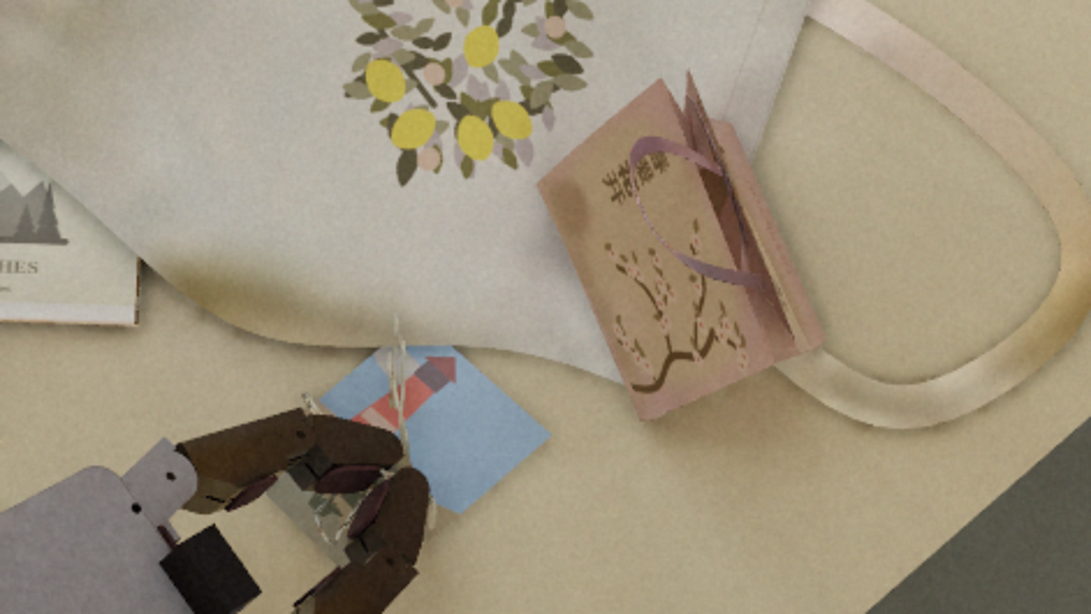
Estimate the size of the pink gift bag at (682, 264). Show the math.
Physical span ≈ 14.9 cm
Endpoints: (616, 113), (734, 382)
Apparent span = √((734 − 616)² + (382 − 113)²) = 294 px
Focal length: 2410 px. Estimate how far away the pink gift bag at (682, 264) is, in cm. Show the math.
Depth = focal length × physical span ÷ apparent span = 2410 × 14.9 ÷ 294 = 122.1 cm
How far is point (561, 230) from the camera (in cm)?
133.1
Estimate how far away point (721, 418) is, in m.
1.368
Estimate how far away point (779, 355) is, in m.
1.339
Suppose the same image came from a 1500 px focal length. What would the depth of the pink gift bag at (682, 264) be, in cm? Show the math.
Depth = focal length × physical span ÷ apparent span = 1500 × 14.9 ÷ 294 = 76.0 cm
